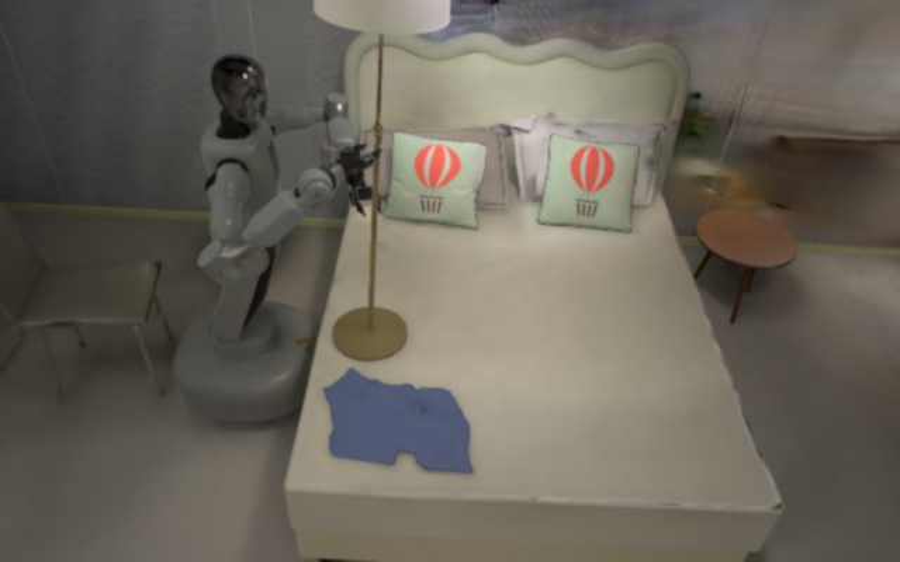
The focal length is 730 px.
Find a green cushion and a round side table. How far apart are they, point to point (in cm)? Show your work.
Green cushion: at (575, 173), depth: about 329.6 cm
Round side table: at (706, 231), depth: about 357.0 cm
Gap across the image: about 73.2 cm
Depth gap = 357.0 - 329.6 = 27.4 cm
Total distance = sqrt(gap across the image^2 + depth gap^2) = sqrt(73.2^2 + 27.4^2) = 78.2 cm
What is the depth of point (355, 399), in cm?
244.4
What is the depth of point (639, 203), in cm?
349.1
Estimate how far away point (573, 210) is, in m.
3.30
